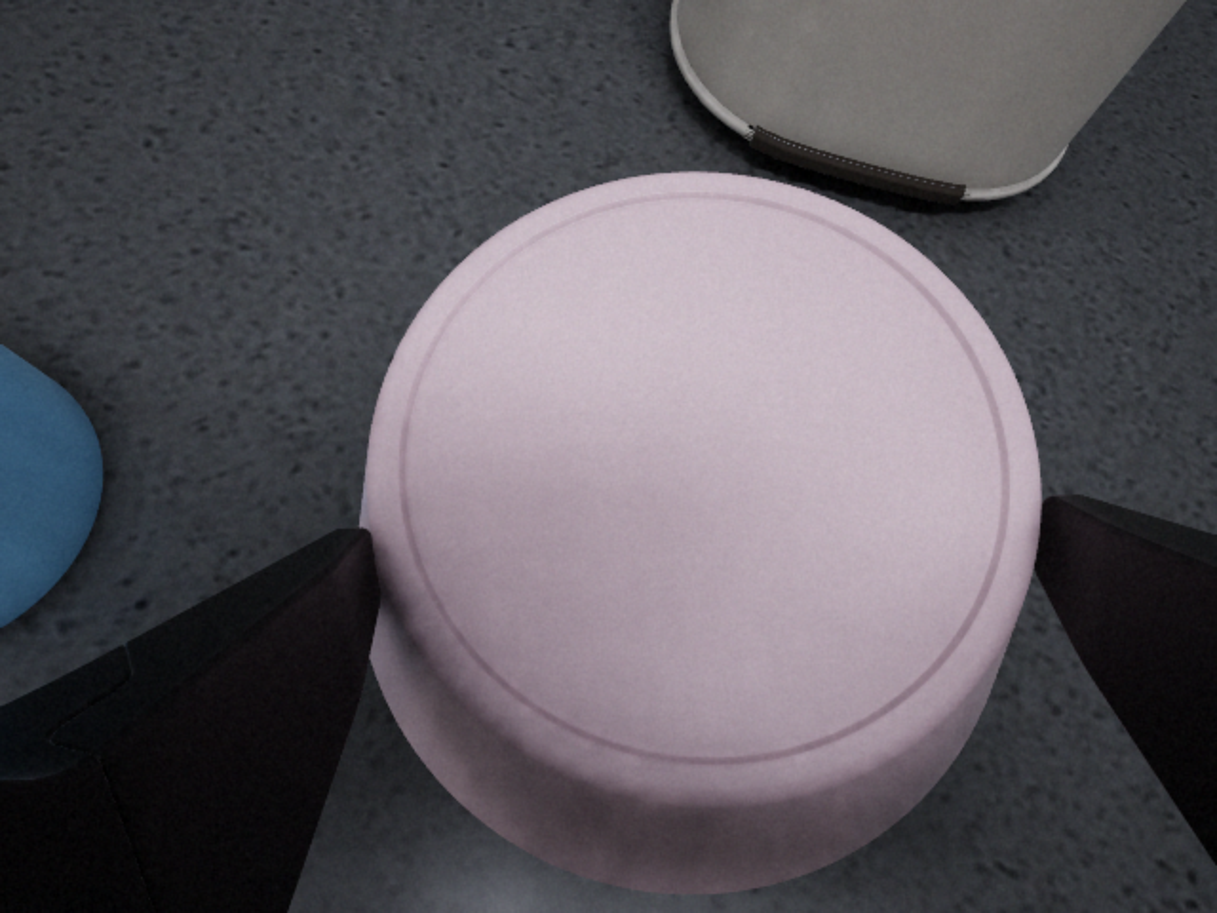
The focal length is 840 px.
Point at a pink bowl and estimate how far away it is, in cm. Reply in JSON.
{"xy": [668, 497], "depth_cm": 10.6}
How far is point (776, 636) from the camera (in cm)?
10.0
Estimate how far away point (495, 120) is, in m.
0.26
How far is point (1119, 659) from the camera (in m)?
0.09
